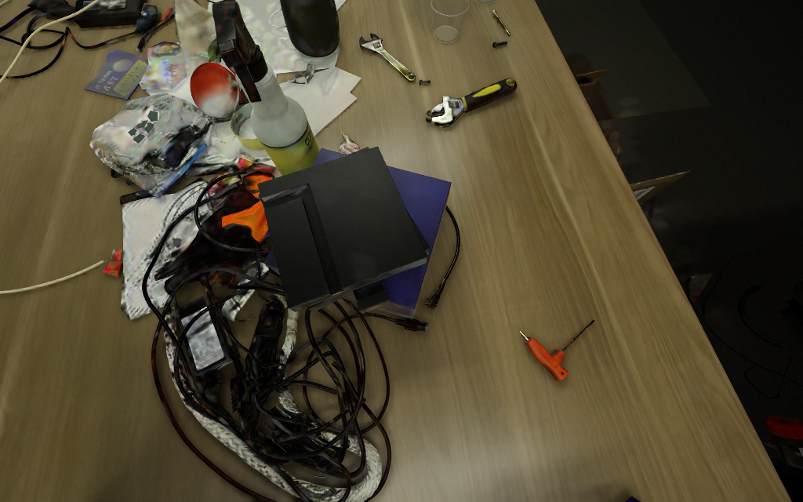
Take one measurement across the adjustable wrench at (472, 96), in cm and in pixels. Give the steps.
Physical size ≈ 17.5 cm
Opposite edges: (426, 121), (510, 77)
Apparent size = √((510 - 426)² + (121 - 77)²) = 95 px
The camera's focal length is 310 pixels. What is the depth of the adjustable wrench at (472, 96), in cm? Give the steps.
Distance = focal length · physical size / apparent size = 310 · 17.5 / 95 = 57.1 cm
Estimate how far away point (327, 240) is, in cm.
32.2
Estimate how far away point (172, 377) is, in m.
0.37
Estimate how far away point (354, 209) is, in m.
0.34
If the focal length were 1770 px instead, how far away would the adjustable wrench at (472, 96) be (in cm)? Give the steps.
Distance = focal length · physical size / apparent size = 1770 · 17.5 / 95 = 326.1 cm
